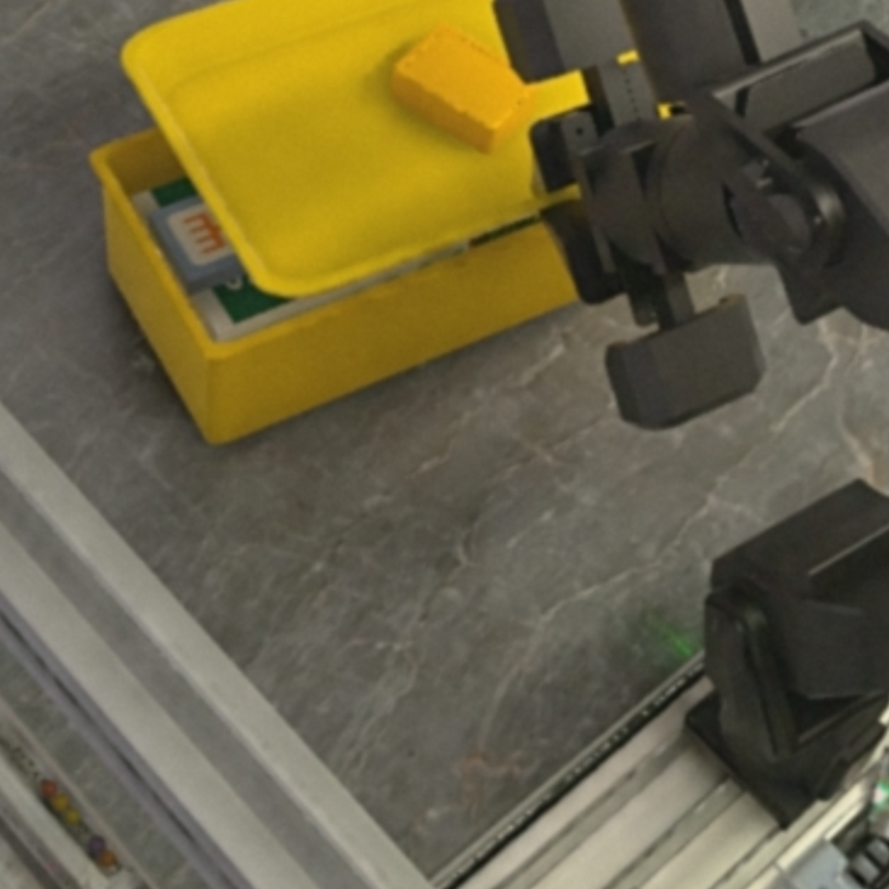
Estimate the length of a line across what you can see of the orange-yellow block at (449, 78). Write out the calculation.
Real span ≈ 5.9 cm
Opposite edges: (408, 53), (522, 122)
Span in pixels = √((522 - 408)² + (122 - 53)²) = 133 px
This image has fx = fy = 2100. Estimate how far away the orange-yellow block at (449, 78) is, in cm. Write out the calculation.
Distance = focal length × real span / span in pixels = 2100 × 5.9 / 133 = 93.2 cm
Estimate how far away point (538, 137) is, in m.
0.837
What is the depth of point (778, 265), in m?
0.730
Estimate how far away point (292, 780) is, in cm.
46.1
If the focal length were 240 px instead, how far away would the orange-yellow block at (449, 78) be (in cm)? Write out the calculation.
Distance = focal length × real span / span in pixels = 240 × 5.9 / 133 = 10.6 cm
